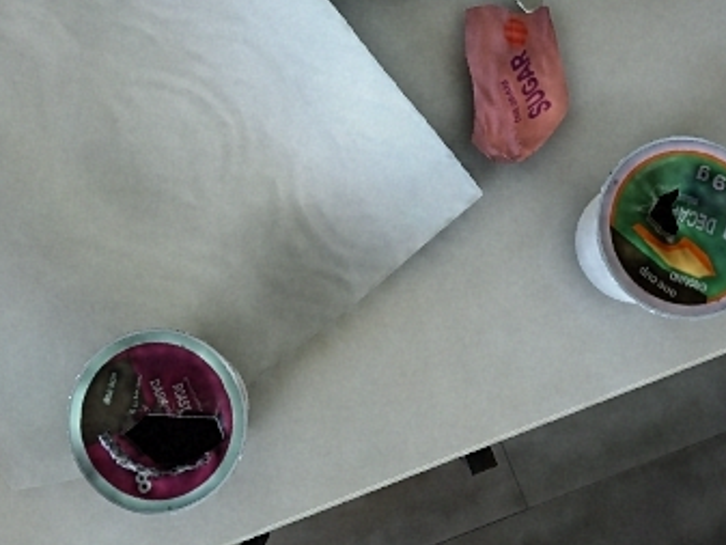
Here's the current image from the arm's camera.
The range from the camera to the spot at pixel (302, 270) is 30.0 centimetres.
Relative to the camera, the pink wrapper near (511, 42) sits at a depth of 30.0 centimetres.
Out of the spot at pixel (369, 526) and the spot at pixel (175, 302), the one further from the camera is the spot at pixel (369, 526).
Straight-line distance, the spot at pixel (472, 429) to the pink wrapper near (511, 42): 12.6 centimetres.
Measured point to point, the spot at pixel (369, 526) and the spot at pixel (369, 462) are 88.8 centimetres apart.
Measured from the camera, the spot at pixel (268, 442) is 29.8 centimetres away.
The distance between the lens and the spot at pixel (369, 462) is 29.8 centimetres.
The camera's distance to the spot at pixel (578, 136) comes out to 30.6 centimetres.
